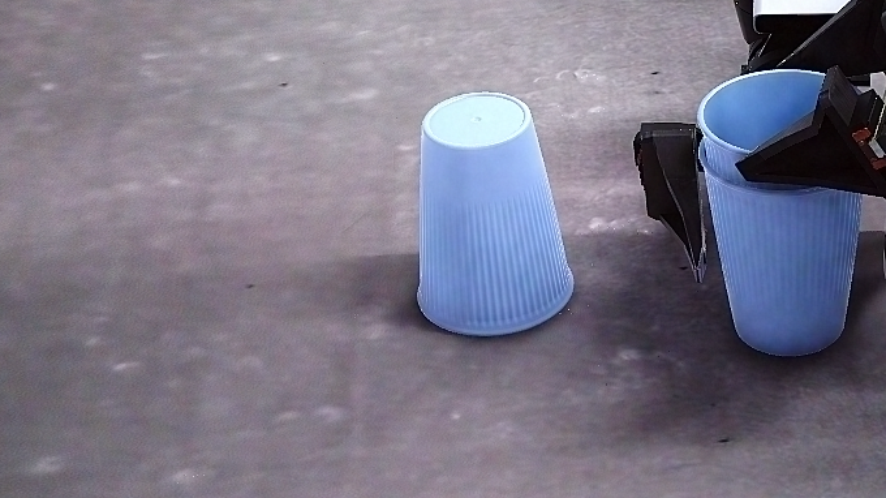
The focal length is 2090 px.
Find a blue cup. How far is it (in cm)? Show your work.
Location: (482, 166)
Endpoints: (495, 92), (495, 336)
Size in pixels = 336 - 92 = 244 px
True size ≈ 12.5 cm
Distance from the camera = focal length * true size / size in pixels = 2090 * 12.5 / 244 = 107.1 cm
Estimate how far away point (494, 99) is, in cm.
107.5
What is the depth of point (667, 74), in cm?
129.9
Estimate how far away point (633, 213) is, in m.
1.17
